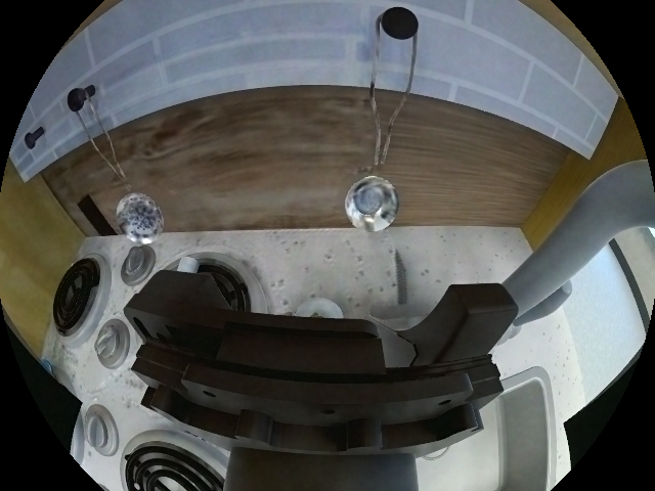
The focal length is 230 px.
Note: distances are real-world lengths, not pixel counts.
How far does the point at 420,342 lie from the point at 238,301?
139 millimetres

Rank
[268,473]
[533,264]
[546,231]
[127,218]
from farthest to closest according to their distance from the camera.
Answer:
1. [546,231]
2. [127,218]
3. [533,264]
4. [268,473]

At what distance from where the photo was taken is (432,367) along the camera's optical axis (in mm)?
38

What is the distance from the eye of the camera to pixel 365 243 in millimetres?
223

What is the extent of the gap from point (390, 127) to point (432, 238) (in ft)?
0.495

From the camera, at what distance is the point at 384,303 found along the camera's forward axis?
7.26 inches

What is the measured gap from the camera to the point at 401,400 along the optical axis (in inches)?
1.06

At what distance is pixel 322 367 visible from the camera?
1.31 inches

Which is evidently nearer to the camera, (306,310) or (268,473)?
(268,473)

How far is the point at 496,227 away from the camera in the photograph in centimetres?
24.3

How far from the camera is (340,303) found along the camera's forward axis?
184 mm

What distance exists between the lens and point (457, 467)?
128 mm

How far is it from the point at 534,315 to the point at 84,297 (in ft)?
1.347

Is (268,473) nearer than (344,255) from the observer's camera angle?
Yes

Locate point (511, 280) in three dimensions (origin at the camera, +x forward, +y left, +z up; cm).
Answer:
(7.6, -8.0, -1.5)

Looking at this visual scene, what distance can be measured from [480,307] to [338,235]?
0.189m

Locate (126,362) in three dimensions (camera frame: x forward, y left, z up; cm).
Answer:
(13.3, 18.7, -10.9)
